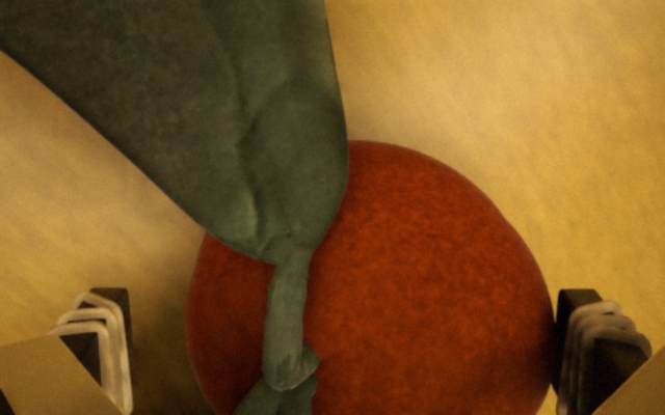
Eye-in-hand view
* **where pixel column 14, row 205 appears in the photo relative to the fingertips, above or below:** Above
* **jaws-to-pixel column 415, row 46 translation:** Right by 2 centimetres / up by 5 centimetres / forward by 3 centimetres
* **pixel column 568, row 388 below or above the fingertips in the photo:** Below
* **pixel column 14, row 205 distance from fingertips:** 8 centimetres
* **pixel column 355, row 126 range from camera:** 19 centimetres
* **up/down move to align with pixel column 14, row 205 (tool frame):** Up by 2 centimetres
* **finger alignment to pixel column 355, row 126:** Right by 0 centimetres / up by 3 centimetres
